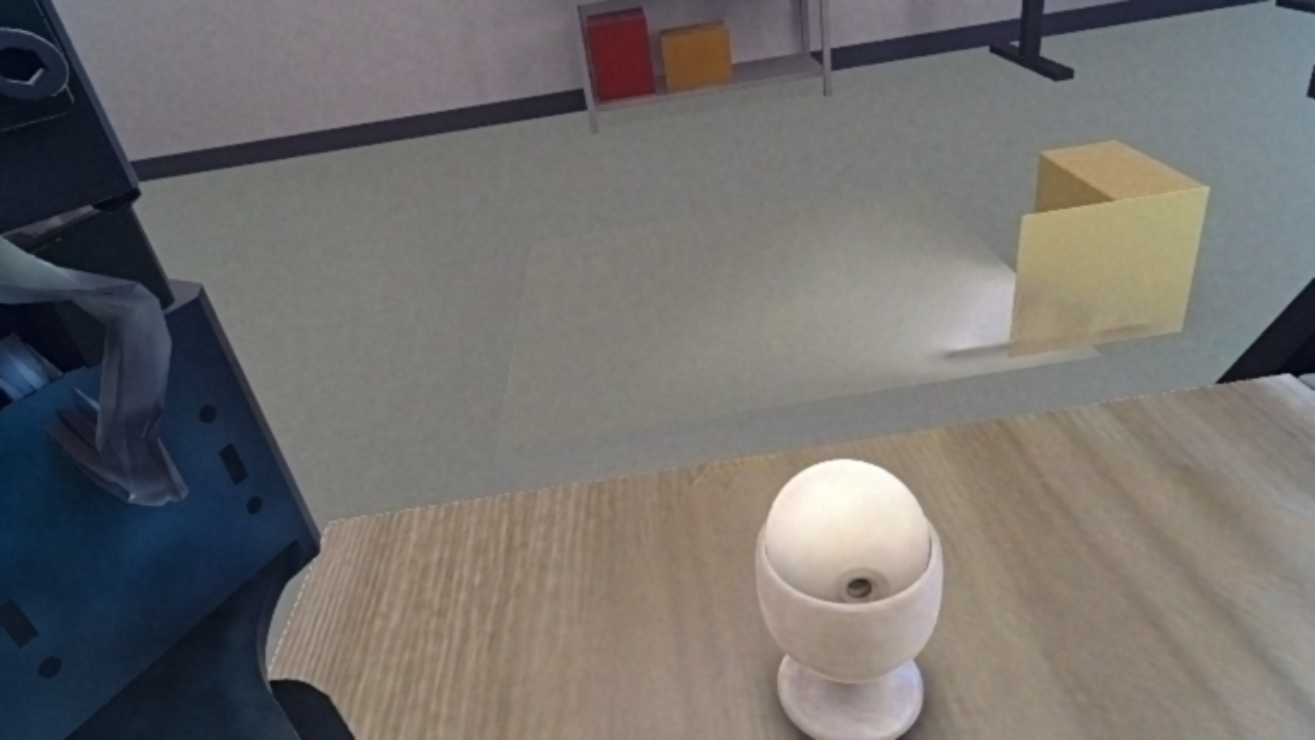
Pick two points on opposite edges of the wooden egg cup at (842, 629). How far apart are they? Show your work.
Physical size ≈ 4.1 cm
Endpoints: (770, 631), (932, 628)
Size in pixels = √((932 − 770)² + (631 − 628)²) = 162 px
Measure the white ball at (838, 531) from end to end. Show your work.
Physical size ≈ 4.0 cm
Endpoints: (765, 531), (927, 531)
Size in pixels = 927 − 765 = 162 px
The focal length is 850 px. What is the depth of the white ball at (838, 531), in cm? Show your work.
Distance from the camera = focal length × physical size ÷ size in pixels = 850 × 4.0 ÷ 162 = 21.0 cm
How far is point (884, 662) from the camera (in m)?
0.21
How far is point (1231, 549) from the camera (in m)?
0.28
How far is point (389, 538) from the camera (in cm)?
34.5
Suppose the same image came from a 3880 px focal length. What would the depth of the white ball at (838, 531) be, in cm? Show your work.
Distance from the camera = focal length × physical size ÷ size in pixels = 3880 × 4.0 ÷ 162 = 95.8 cm
